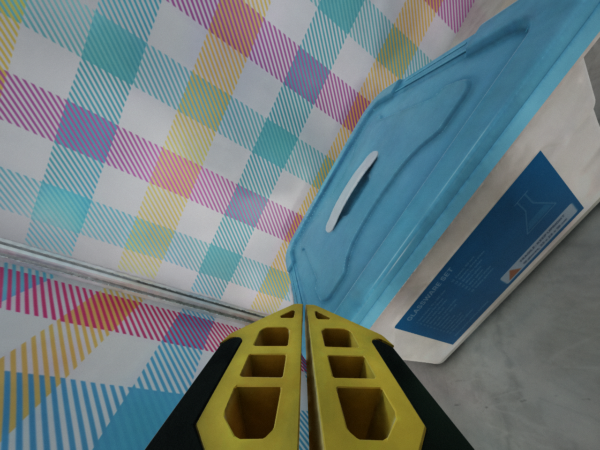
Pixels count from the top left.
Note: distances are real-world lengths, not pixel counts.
Query: Kindly provide the distance between point (90, 329) and point (557, 152). Tell me briefly.
Result: Around 674 millimetres.
Query: Give me the depth of point (107, 240). Tell me briefly.
Result: Approximately 425 millimetres.
Query: how far is point (56, 91) from point (316, 118) in real life
Tell me briefly.
Result: Straight line: 528 millimetres.
Query: How distant is point (230, 191) from point (107, 240)? Tell me briefly.
Result: Estimated: 309 millimetres.
Query: Please tell me the depth of point (557, 152) as seen from the camera. Tell me briefly.
Result: 136 millimetres from the camera.
Query: Depth estimate for point (230, 191), please. Tell me briefly.
Result: Estimated at 454 millimetres.
Query: what's the gap in depth from point (561, 186) to point (316, 118)
Tell me briefly.
Result: 305 millimetres behind.
Query: Camera-to-point (56, 91) range? Tell me briefly.
Result: 347 millimetres.
